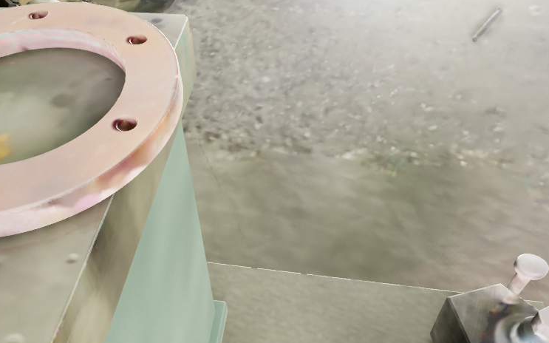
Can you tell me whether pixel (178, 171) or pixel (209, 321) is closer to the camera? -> Pixel (178, 171)
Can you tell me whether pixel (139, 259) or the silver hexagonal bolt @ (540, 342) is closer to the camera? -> Pixel (139, 259)
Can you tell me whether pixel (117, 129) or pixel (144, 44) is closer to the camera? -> Pixel (117, 129)
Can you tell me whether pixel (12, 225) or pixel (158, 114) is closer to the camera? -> Pixel (12, 225)
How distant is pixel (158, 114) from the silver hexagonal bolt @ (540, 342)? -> 25.4 inches
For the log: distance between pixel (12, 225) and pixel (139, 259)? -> 6.4 inches
